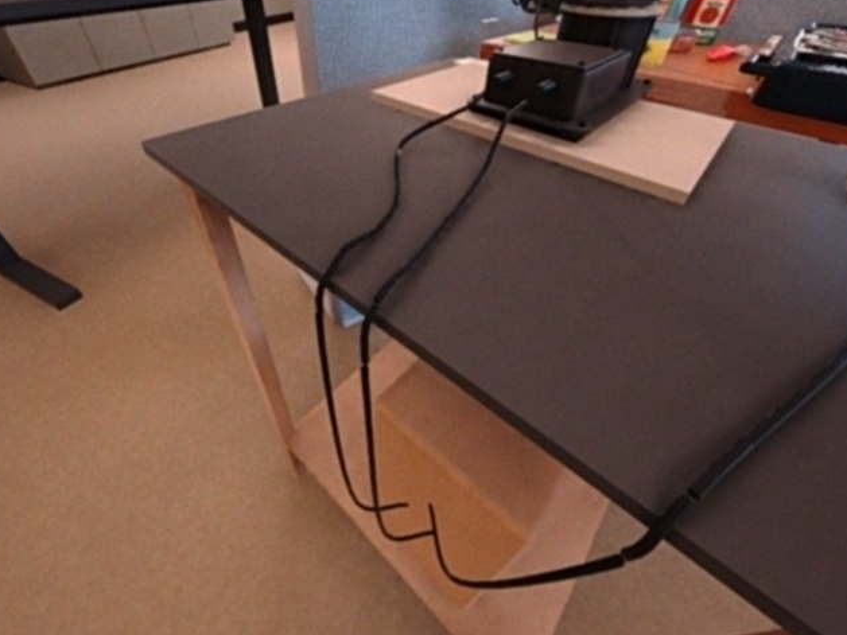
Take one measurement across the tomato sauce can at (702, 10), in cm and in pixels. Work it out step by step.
True size ≈ 6.8 cm
Edge pixels: (689, 4), (725, 22)
Apparent size = √((725 − 689)² + (22 − 4)²) = 40 px
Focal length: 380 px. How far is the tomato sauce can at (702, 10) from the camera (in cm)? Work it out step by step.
Distance = focal length × true size ÷ apparent size = 380 × 6.8 ÷ 40 = 64.6 cm
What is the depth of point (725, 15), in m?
0.662
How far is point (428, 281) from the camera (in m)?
0.207
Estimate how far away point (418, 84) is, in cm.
45.1
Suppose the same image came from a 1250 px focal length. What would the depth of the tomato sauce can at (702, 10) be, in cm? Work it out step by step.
Distance = focal length × true size ÷ apparent size = 1250 × 6.8 ÷ 40 = 212.5 cm
